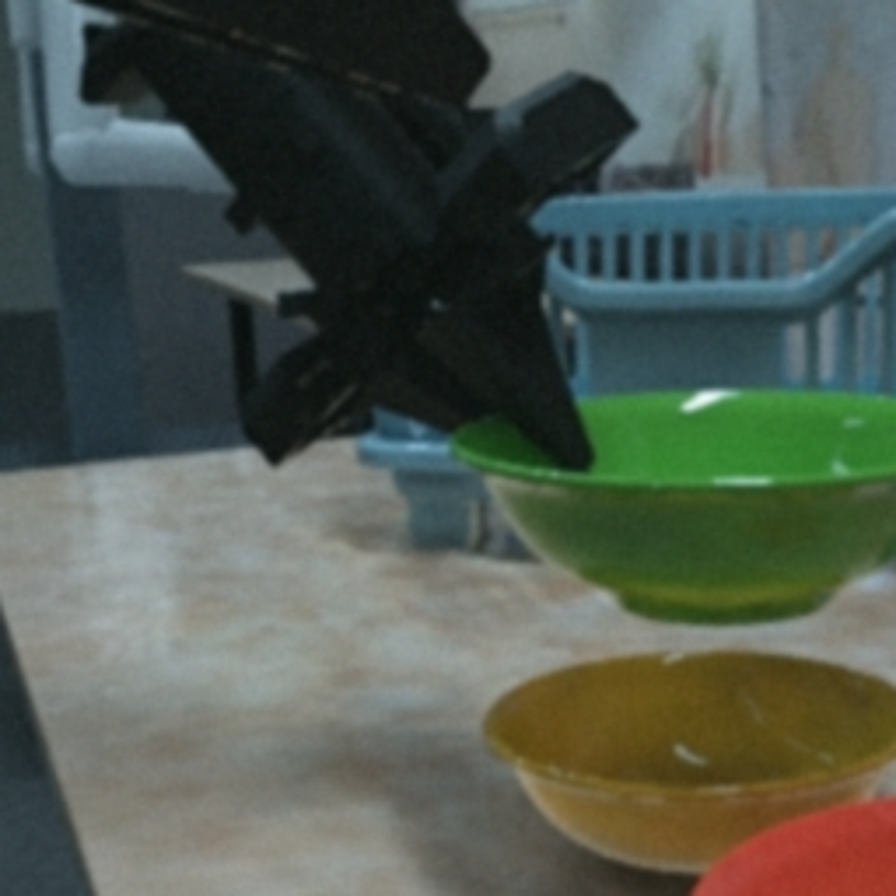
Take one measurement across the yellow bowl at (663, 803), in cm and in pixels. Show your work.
Physical size ≈ 11.7 cm
Edges: (511, 764), (888, 764)
Size in pixels = 888 - 511 = 377 px
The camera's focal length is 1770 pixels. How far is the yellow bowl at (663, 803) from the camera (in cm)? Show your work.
Depth = focal length · physical size / size in pixels = 1770 · 11.7 / 377 = 54.9 cm
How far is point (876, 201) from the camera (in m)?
1.154
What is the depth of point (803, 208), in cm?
116.9
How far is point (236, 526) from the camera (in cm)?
114.2
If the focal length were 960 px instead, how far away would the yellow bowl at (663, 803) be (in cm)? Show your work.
Depth = focal length · physical size / size in pixels = 960 · 11.7 / 377 = 29.8 cm
